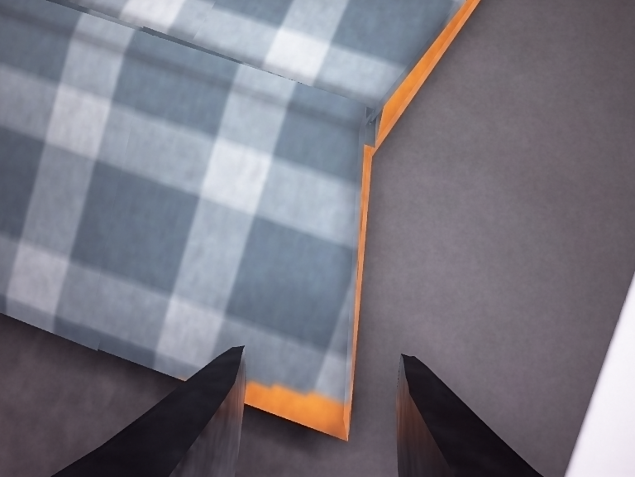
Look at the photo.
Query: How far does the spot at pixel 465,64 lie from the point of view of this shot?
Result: 185 mm.
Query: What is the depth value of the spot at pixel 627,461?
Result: That's 158 mm.
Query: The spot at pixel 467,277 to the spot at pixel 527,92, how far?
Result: About 58 mm, straight-line.
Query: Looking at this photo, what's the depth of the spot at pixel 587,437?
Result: I'd say 160 mm.
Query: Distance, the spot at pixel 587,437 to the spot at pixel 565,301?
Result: It's about 35 mm.
